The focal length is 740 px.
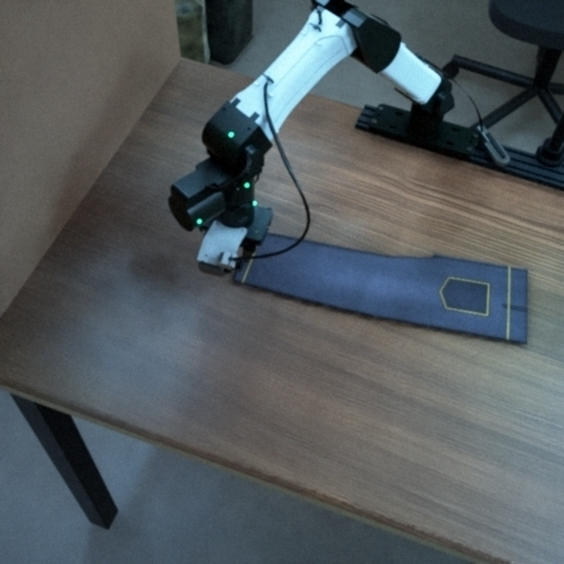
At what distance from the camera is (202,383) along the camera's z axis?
1101 mm

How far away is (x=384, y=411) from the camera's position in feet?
3.550

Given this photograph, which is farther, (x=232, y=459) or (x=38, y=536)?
(x=38, y=536)

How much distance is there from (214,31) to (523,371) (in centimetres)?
179.8

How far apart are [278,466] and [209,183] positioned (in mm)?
402

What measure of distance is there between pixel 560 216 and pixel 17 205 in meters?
0.907

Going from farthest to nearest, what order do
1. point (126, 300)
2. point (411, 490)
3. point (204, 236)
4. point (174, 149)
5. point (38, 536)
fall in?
point (38, 536), point (174, 149), point (126, 300), point (204, 236), point (411, 490)

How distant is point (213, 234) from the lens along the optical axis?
1102 mm

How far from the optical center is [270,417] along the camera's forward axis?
107.3cm

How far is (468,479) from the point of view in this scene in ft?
3.369

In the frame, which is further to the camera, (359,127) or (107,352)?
(359,127)

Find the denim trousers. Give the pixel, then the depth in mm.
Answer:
(370,288), 1195 mm

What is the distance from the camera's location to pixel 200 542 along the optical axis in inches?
66.62

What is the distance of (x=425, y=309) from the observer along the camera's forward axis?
117.4cm

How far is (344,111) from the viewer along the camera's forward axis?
4.734ft

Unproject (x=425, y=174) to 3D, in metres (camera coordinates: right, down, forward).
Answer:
(0.262, -0.197, 1.353)

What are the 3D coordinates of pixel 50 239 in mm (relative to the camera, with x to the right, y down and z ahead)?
(-385, -71, 1234)

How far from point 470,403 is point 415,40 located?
197.8 cm
